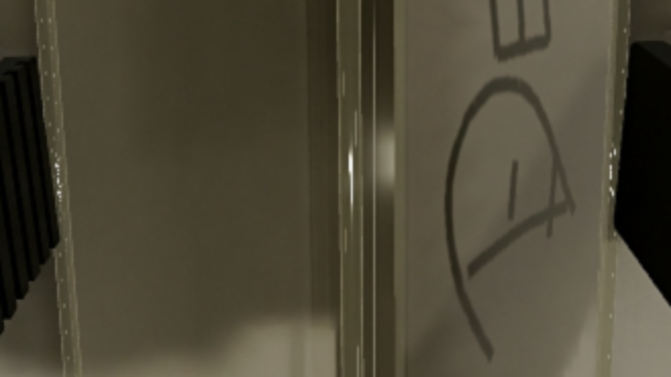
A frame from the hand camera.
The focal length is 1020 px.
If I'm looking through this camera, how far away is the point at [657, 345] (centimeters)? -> 13.4 cm
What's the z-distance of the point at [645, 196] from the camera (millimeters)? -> 99 mm
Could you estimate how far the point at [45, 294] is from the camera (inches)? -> 5.2 in
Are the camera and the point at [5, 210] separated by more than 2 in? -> yep
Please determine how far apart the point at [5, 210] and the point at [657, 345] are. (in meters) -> 0.086 m
